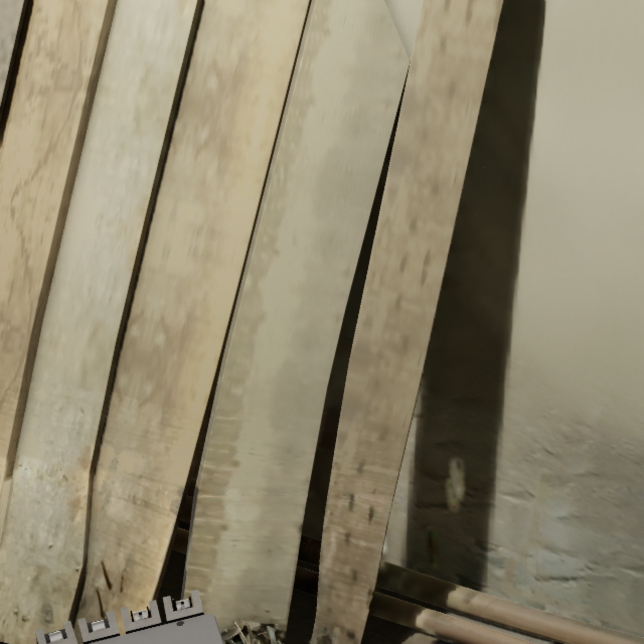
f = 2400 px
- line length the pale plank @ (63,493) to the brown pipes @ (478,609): 0.48 m.
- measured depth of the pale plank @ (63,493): 2.43 m.
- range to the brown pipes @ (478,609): 2.59 m.
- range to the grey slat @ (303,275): 2.38 m.
